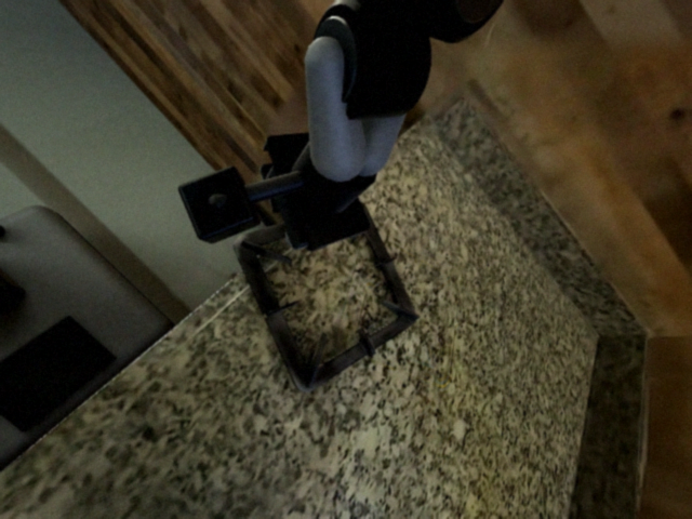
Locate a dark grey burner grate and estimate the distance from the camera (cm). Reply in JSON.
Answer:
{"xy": [305, 375], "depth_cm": 30.2}

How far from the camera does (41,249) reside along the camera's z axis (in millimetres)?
722

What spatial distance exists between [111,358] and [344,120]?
85.7 centimetres

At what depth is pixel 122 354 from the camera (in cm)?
74.3

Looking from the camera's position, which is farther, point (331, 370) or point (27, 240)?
point (27, 240)

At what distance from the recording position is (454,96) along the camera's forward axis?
0.516 meters

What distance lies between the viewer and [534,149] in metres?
0.497

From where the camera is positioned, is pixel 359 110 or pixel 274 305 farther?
pixel 274 305

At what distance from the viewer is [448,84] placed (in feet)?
1.674

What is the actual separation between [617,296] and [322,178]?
65.7cm

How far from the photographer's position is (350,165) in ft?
0.647

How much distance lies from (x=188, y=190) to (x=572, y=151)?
550 mm

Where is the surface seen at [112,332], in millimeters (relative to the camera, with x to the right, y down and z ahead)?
(-585, 183, 745)

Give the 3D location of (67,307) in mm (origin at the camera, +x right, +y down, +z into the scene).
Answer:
(-672, 116, 716)

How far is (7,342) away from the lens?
653 mm

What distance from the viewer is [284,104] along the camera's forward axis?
74.6 cm

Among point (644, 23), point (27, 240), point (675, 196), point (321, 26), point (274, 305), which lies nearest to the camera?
point (321, 26)

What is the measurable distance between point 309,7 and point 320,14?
26mm
